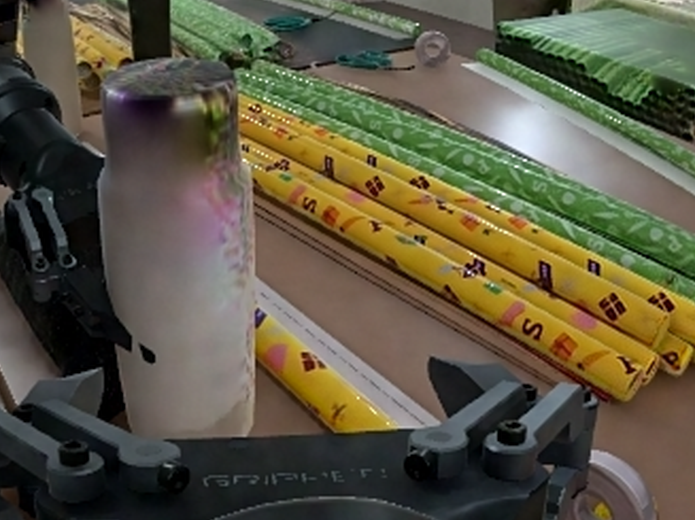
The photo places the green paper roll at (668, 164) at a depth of 89.1 centimeters.
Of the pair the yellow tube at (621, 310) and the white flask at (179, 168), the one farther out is the yellow tube.
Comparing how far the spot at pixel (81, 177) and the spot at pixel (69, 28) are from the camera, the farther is the spot at pixel (69, 28).
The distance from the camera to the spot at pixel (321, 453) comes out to 13.5 centimeters.
